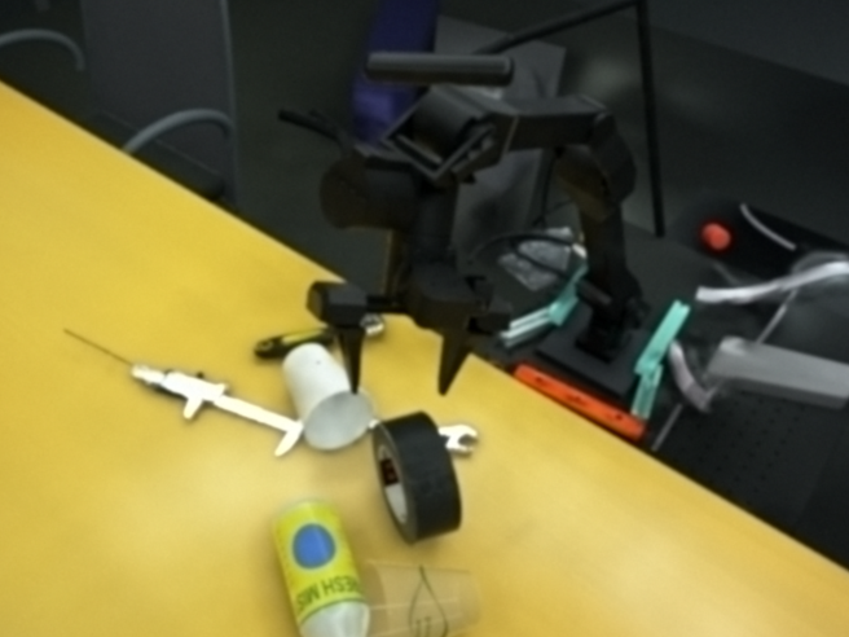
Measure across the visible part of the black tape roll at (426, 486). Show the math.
True span: about 12.2 cm
Opposite edges: (400, 415), (435, 538)
Apparent span = sqrt((435 - 400)^2 + (538 - 415)^2) = 128 px
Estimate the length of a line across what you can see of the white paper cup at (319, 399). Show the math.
True span: about 12.6 cm
Opposite edges: (283, 363), (358, 438)
Apparent span = sqrt((358 - 283)^2 + (438 - 363)^2) = 106 px
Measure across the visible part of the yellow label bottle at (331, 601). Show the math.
True span: about 6.3 cm
Opposite edges: (295, 613), (362, 591)
Apparent span = sqrt((362 - 295)^2 + (613 - 591)^2) = 71 px
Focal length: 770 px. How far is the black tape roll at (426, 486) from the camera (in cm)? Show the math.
Depth = focal length * true span / apparent span = 770 * 12.2 / 128 = 73.4 cm
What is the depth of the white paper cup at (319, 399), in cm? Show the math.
Depth = focal length * true span / apparent span = 770 * 12.6 / 106 = 91.5 cm
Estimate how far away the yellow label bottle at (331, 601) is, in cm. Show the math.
Depth = focal length * true span / apparent span = 770 * 6.3 / 71 = 68.3 cm
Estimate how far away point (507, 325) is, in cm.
72.0
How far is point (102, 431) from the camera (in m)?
0.895
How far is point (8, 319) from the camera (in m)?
1.023
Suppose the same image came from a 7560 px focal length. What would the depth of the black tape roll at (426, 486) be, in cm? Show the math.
Depth = focal length * true span / apparent span = 7560 * 12.2 / 128 = 720.6 cm
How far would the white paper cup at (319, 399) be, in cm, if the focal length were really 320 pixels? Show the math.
Depth = focal length * true span / apparent span = 320 * 12.6 / 106 = 38.0 cm
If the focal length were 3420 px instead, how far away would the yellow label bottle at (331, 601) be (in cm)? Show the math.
Depth = focal length * true span / apparent span = 3420 * 6.3 / 71 = 303.5 cm
